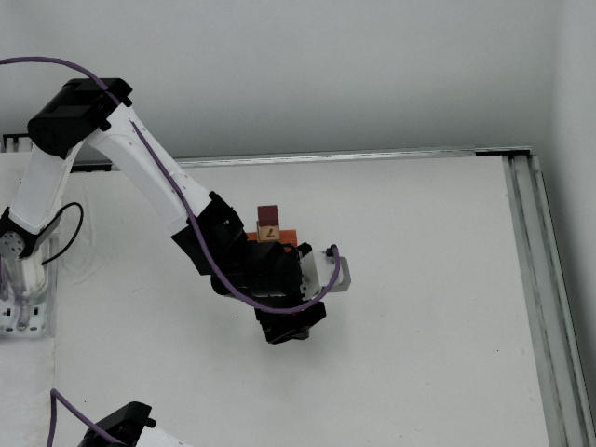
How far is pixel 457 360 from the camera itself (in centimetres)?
317.3

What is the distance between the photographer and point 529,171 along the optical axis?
137.49 inches

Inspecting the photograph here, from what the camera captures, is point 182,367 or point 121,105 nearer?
point 121,105

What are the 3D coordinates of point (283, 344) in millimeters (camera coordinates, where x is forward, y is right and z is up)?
(3197, -21, -176)

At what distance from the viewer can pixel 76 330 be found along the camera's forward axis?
10.559 feet

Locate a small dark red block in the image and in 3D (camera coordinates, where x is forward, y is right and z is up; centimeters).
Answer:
[271, 212], at (322.3, -3.9, 1.6)

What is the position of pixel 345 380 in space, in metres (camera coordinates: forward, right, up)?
(3.147, 0.068, -0.226)

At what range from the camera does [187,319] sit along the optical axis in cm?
323.2

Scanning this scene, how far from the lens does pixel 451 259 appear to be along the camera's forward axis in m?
3.319

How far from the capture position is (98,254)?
10.919 feet

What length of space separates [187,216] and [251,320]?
365 millimetres

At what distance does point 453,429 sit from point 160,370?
433 millimetres

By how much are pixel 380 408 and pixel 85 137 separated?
1.940 ft

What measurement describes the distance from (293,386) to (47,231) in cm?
41.9

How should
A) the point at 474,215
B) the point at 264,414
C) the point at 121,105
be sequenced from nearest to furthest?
the point at 121,105 → the point at 264,414 → the point at 474,215

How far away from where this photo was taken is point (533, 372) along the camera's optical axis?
3.157m

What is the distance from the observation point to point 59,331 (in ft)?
10.555

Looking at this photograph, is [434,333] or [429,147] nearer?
[434,333]
